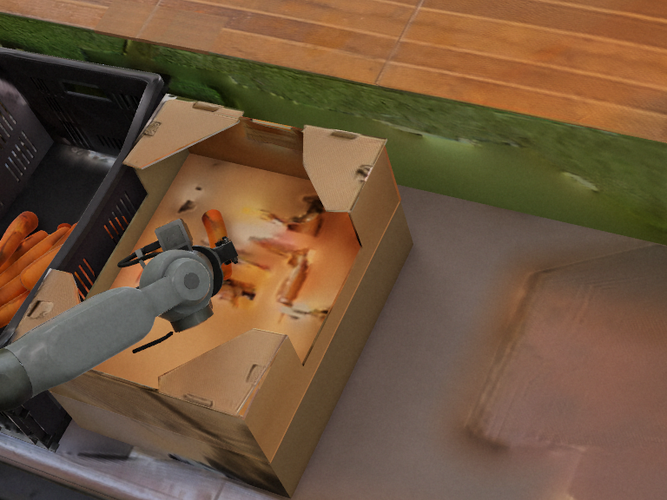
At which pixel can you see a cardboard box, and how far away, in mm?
[330,376], 1859 mm

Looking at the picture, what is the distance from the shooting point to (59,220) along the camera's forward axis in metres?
2.235

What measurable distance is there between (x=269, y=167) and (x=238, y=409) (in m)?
0.526

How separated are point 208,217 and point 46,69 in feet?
1.391

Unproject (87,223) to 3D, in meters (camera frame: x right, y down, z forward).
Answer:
(-0.382, -0.041, 1.914)

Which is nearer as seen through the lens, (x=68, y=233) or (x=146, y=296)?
(x=146, y=296)

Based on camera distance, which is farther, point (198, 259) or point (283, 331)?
point (283, 331)

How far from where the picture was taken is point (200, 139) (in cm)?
194.1

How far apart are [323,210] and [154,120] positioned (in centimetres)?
31.1

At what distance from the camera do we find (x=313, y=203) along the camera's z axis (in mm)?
1979

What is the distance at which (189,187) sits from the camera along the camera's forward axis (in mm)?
2058

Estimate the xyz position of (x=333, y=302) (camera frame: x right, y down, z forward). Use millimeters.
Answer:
(1, 77, 1810)

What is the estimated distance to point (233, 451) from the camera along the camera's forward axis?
1760 millimetres

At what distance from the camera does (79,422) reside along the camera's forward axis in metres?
1.965

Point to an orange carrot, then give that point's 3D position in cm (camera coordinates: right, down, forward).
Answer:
(8, 240), at (-55.7, -1.6, 211.0)

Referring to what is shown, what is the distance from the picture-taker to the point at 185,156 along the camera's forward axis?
6.870 feet

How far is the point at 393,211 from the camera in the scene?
1934 mm

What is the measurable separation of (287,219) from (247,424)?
1.440 feet
